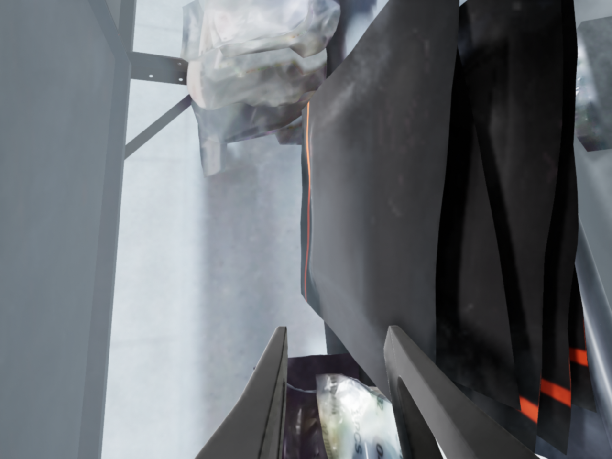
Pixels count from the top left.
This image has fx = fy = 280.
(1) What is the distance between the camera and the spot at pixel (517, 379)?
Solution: Approx. 12.6 cm
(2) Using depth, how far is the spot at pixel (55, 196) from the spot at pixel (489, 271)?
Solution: Approx. 45.4 cm
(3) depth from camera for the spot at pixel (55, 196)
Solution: Approx. 34.9 cm
